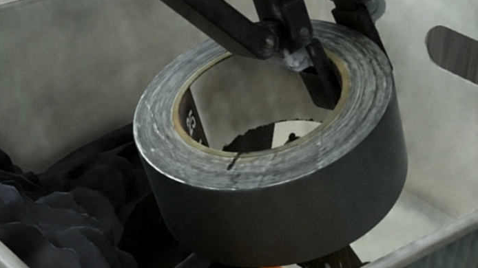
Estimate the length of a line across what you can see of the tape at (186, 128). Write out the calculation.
Real span ≈ 11.5 cm
Edge pixels: (145, 171), (401, 122)
Span in the image = √((401 − 145)² + (171 − 122)²) = 261 px
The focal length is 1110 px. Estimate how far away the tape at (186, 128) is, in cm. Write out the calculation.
Distance from the camera = focal length × real span ÷ span in the image = 1110 × 11.5 ÷ 261 = 48.9 cm
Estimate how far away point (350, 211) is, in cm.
47.8
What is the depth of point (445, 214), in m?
0.74
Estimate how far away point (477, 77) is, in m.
1.03
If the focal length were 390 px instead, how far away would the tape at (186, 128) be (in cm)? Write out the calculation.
Distance from the camera = focal length × real span ÷ span in the image = 390 × 11.5 ÷ 261 = 17.2 cm
